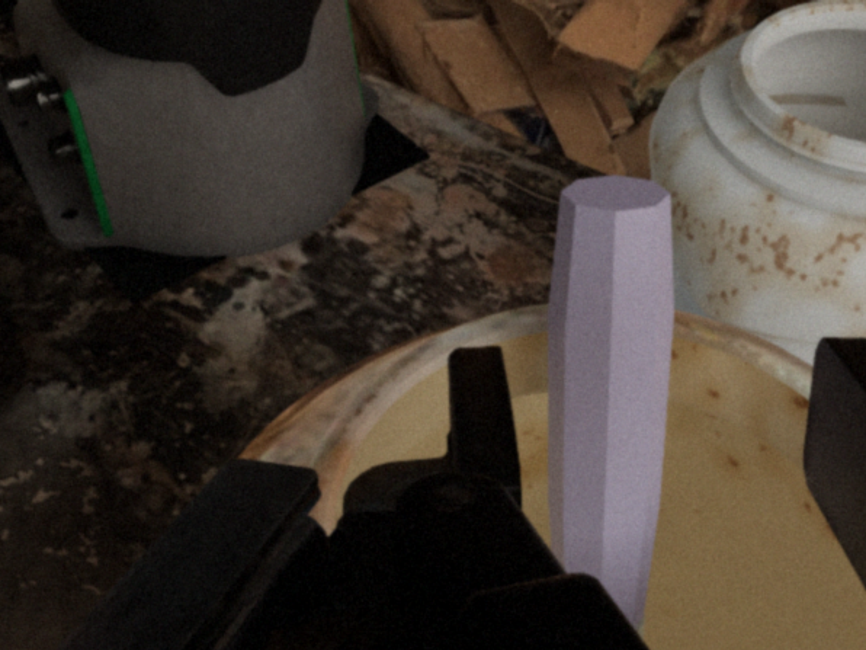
[request] Horizontal and vertical move so the jaws point at the spot at pixel column 759, row 519 in inches? No need to be exact. Answer in a sentence.
[reply] That's 2 inches to the right and 4 inches down.
[request] On the wrist camera, does the arm need to shift up or down to be pointed dead at the putty knife? Answer in a sentence.
[reply] It has to go down to point at the putty knife.
[request] Ignoring left-right and up-down, how far ahead of the fingers along the gripper's axis is the spot at pixel column 759, row 519 in inches? No need to be exact. Tell me briefly.
[reply] Approximately 5 inches.
